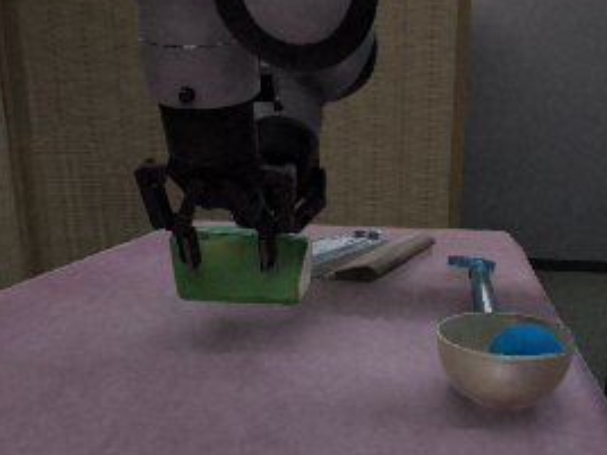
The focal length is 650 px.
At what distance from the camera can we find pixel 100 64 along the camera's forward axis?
1.602 m

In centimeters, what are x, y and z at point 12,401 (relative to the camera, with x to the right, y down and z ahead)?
(-22.7, 14.3, 55.5)

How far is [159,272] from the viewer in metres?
0.991

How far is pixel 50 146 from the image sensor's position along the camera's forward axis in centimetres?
161.2

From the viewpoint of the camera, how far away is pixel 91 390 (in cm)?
57.2

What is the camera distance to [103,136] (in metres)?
1.626

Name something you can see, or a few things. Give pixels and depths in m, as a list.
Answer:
- brown folded sheet [381, 261]: 0.944 m
- beige bowl [492, 379]: 0.470 m

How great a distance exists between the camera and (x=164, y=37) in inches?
19.99

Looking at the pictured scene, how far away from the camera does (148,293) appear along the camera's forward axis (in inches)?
34.63

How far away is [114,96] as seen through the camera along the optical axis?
63.64 inches

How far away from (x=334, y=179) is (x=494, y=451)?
131.2 centimetres

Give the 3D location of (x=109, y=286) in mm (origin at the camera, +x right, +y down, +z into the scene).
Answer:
(-248, 84, 916)
